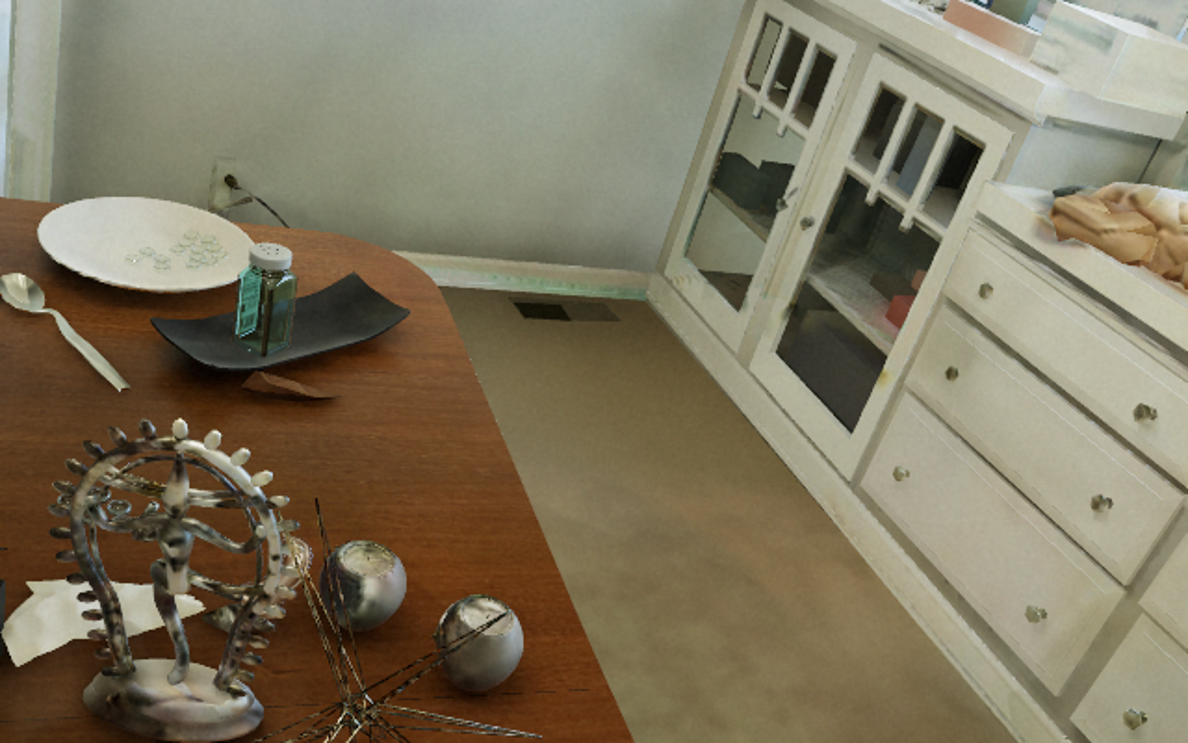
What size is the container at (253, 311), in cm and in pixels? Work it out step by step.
Real span ~ 8.8 cm
Edges: (259, 356), (268, 269)
Span in the image = sqrt((268 - 259)**2 + (356 - 269)**2) = 87 px
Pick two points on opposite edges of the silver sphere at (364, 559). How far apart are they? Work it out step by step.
Real span ~ 3.5 cm
Edges: (343, 559), (391, 559)
Span in the image = 391 - 343 = 48 px
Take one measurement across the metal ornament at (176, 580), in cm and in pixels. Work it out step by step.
Real span ~ 13.1 cm
Edges: (65, 580), (280, 580)
Span in the image = 280 - 65 = 215 px
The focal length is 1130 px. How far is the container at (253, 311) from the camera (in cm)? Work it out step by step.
Distance from the camera = focal length * real span / span in the image = 1130 * 8.8 / 87 = 114.3 cm
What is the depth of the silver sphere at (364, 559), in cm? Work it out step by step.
Distance from the camera = focal length * real span / span in the image = 1130 * 3.5 / 48 = 82.4 cm
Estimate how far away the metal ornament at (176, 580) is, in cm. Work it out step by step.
Distance from the camera = focal length * real span / span in the image = 1130 * 13.1 / 215 = 68.9 cm
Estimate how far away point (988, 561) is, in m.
2.270
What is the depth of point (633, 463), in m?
2.696
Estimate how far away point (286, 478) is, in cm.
97.7
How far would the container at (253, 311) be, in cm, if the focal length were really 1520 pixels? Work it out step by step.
Distance from the camera = focal length * real span / span in the image = 1520 * 8.8 / 87 = 153.7 cm
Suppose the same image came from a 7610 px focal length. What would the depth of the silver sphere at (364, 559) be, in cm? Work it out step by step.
Distance from the camera = focal length * real span / span in the image = 7610 * 3.5 / 48 = 554.9 cm
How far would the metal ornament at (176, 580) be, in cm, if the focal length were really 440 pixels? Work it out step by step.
Distance from the camera = focal length * real span / span in the image = 440 * 13.1 / 215 = 26.8 cm
